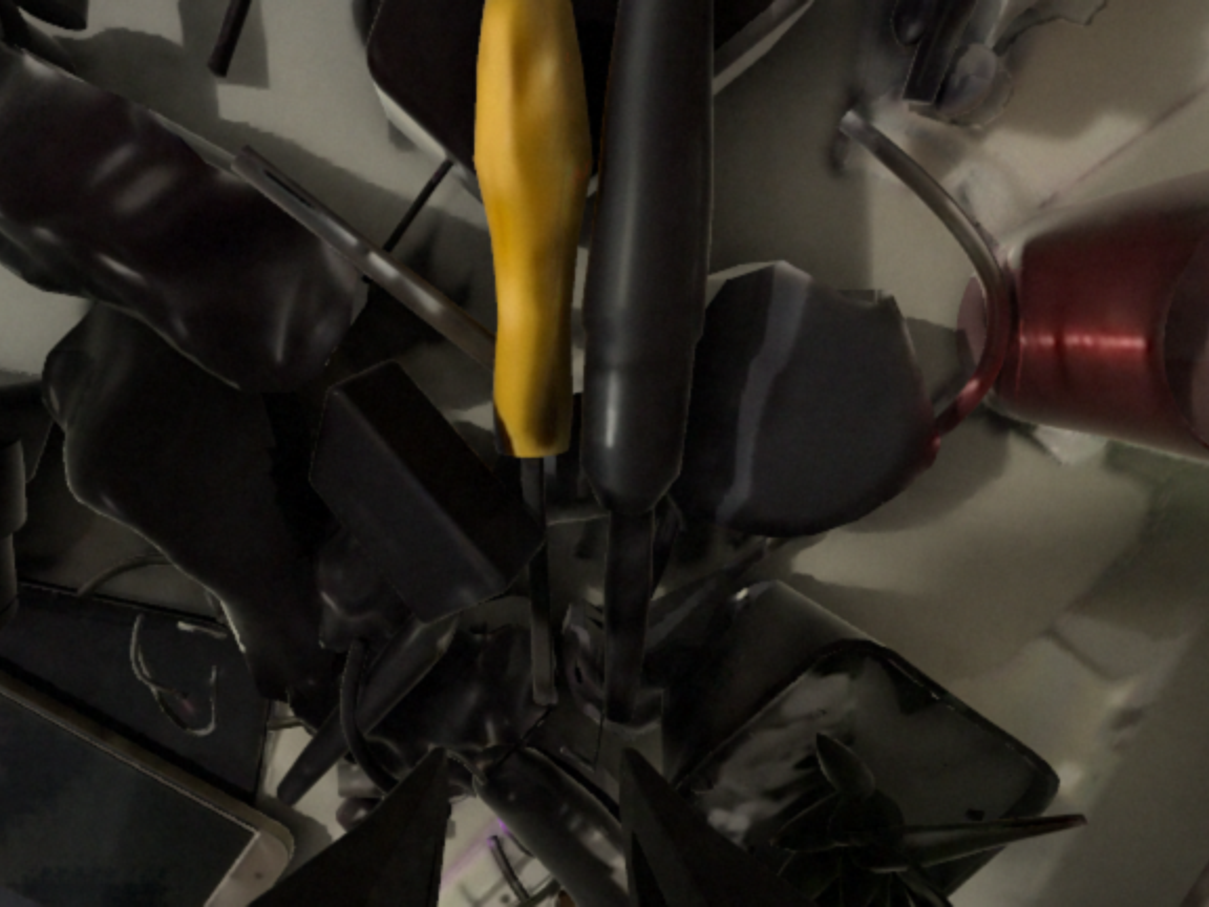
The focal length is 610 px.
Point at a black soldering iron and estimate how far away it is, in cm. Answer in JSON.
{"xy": [662, 221], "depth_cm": 12.0}
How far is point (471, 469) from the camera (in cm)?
14.1
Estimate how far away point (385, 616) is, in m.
0.165
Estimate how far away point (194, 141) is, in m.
0.127
